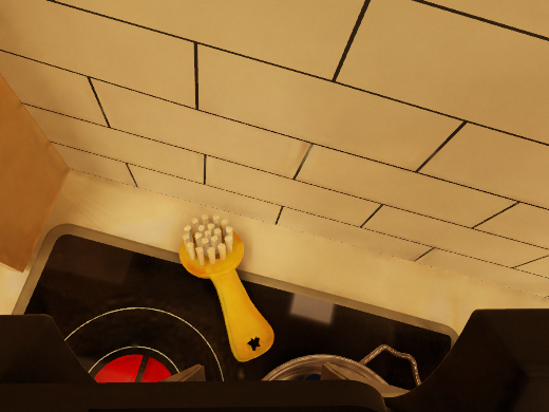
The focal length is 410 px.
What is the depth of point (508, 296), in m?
0.29
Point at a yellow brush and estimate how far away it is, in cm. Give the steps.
Position in the image: (221, 262)
Edges: (193, 218), (267, 350)
Apparent size = sqrt((267 - 193)^2 + (350 - 218)^2) = 151 px
Physical size: about 9.3 cm
Distance from the camera = focal length * physical size / apparent size = 410 * 9.3 / 151 = 25.3 cm
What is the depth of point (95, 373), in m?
0.24
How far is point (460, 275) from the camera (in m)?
0.29
